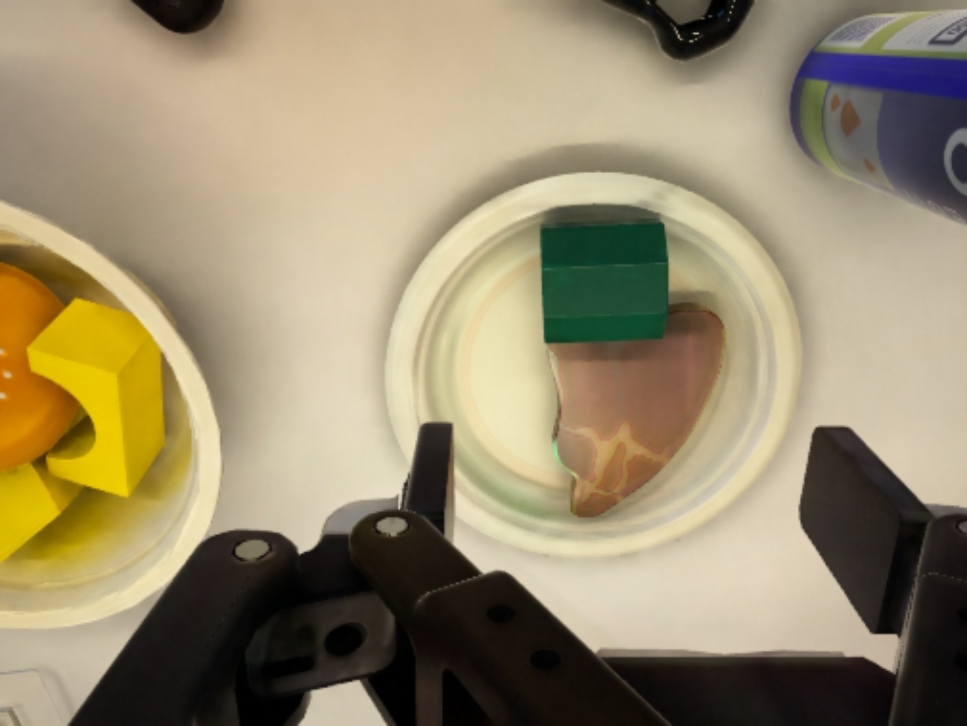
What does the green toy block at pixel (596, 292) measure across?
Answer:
1.6 in
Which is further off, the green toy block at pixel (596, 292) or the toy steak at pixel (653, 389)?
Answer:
the toy steak
